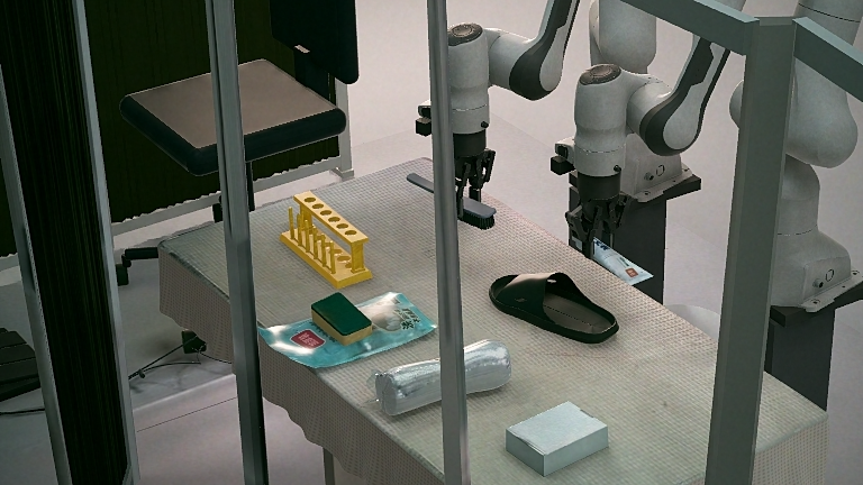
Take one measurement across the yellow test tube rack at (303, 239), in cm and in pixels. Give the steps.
Real size ≈ 11.2 cm
Opposite edges: (309, 264), (346, 221)
Apparent size = √((346 − 309)² + (264 − 221)²) = 57 px
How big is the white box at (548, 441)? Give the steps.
Real size ≈ 14.4 cm
Opposite edges: (516, 457), (598, 419)
Apparent size = √((598 − 516)² + (457 − 419)²) = 90 px
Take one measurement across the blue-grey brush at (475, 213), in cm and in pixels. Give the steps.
Real size ≈ 5.8 cm
Opposite edges: (464, 209), (494, 221)
Apparent size = √((494 − 464)² + (221 − 209)²) = 32 px
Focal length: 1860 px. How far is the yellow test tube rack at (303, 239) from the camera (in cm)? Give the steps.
Depth = focal length × real size / apparent size = 1860 × 11.2 / 57 = 365.5 cm
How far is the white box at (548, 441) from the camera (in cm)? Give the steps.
Depth = focal length × real size / apparent size = 1860 × 14.4 / 90 = 297.6 cm
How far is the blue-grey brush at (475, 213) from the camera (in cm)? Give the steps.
Depth = focal length × real size / apparent size = 1860 × 5.8 / 32 = 337.1 cm
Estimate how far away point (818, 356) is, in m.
3.353
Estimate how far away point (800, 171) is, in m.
3.204
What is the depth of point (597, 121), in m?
3.105
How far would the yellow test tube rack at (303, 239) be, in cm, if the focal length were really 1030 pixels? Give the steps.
Depth = focal length × real size / apparent size = 1030 × 11.2 / 57 = 202.4 cm
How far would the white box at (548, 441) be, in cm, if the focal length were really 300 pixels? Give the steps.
Depth = focal length × real size / apparent size = 300 × 14.4 / 90 = 48.0 cm
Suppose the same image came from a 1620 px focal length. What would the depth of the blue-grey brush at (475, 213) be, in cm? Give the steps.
Depth = focal length × real size / apparent size = 1620 × 5.8 / 32 = 293.6 cm
